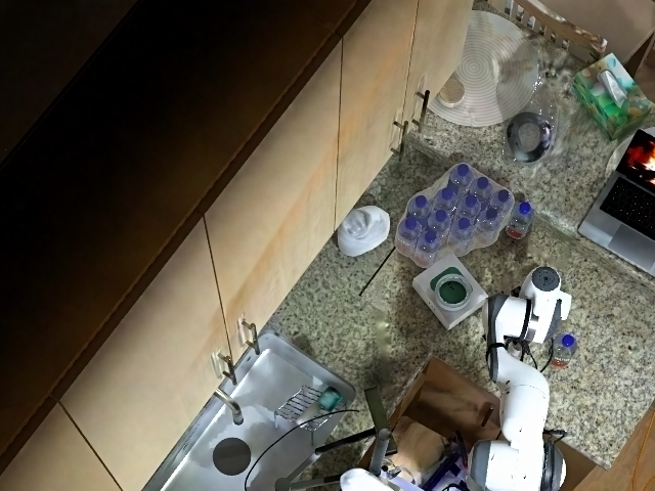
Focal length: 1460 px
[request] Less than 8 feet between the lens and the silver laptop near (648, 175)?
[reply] no
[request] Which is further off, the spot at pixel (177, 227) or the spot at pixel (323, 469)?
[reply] the spot at pixel (323, 469)
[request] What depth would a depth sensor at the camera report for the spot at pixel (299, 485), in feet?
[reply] about 12.1 feet
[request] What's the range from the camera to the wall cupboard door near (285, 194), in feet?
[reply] about 9.4 feet
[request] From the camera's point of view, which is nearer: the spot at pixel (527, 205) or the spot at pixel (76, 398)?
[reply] the spot at pixel (76, 398)
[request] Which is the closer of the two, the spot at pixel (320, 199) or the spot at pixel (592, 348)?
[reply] the spot at pixel (320, 199)
